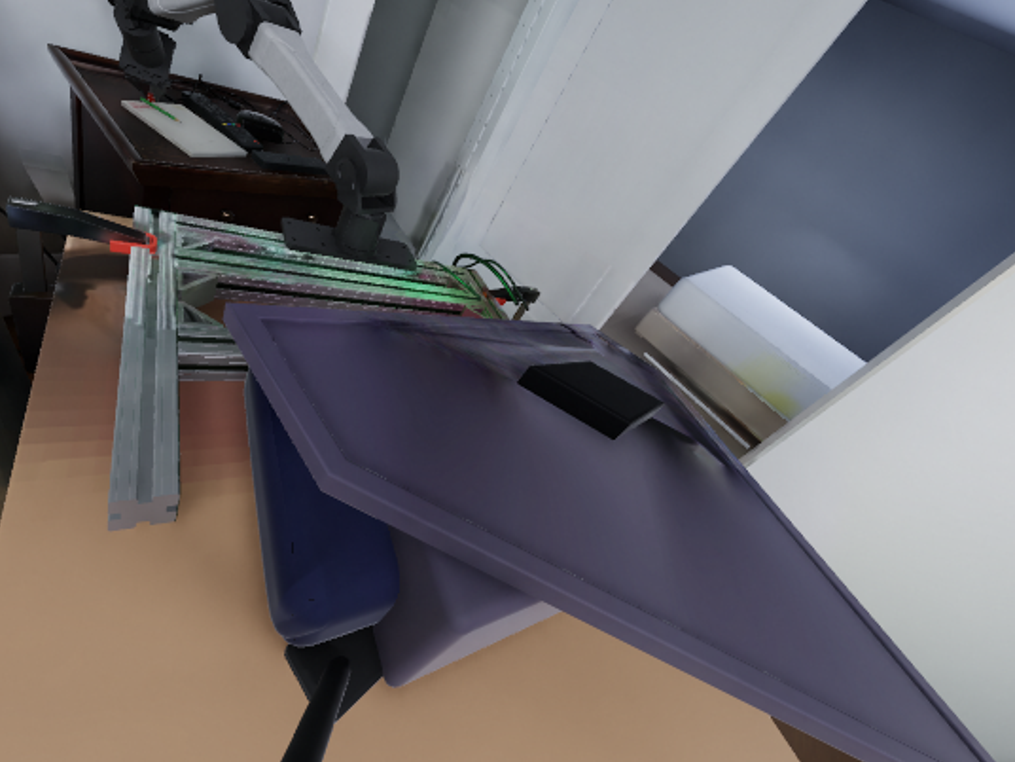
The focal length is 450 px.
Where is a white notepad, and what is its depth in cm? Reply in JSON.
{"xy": [213, 141], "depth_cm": 90.2}
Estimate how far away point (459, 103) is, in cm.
214.9
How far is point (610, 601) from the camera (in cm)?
29.0
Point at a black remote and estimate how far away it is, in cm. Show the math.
Location: (239, 131)
Edges: (183, 91), (259, 151)
Apparent size = √((259 - 183)² + (151 - 91)²) = 97 px
Physical size ≈ 21.8 cm
Depth = focal length · physical size / apparent size = 450 · 21.8 / 97 = 101.1 cm
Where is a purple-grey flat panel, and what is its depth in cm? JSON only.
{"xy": [453, 465], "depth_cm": 31.6}
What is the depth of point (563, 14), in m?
1.710
